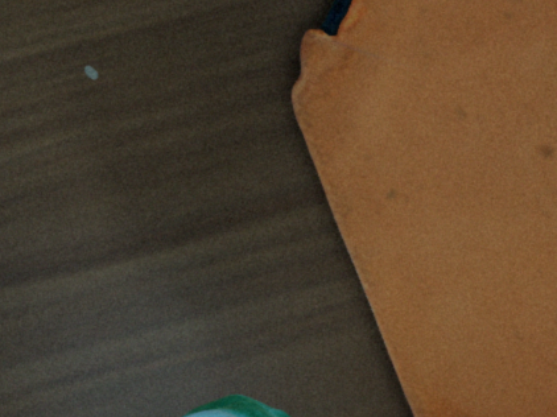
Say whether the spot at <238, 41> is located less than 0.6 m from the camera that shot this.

Yes

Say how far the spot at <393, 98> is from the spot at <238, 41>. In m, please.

0.063 m

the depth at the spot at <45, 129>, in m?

0.255 m

